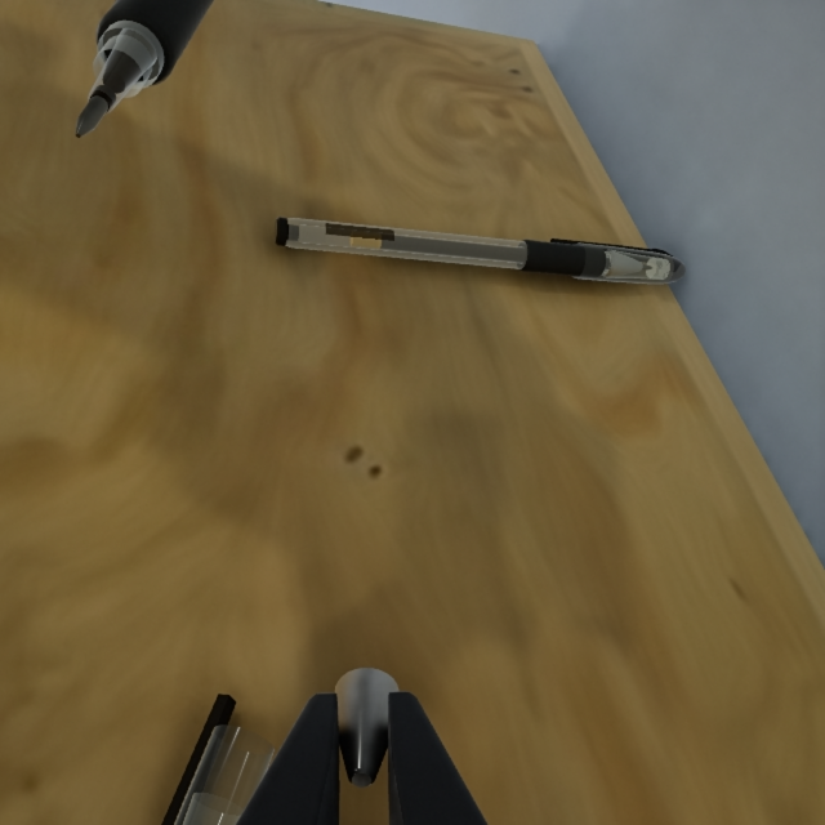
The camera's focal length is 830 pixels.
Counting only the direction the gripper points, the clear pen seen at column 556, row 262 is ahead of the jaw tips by eight inches.
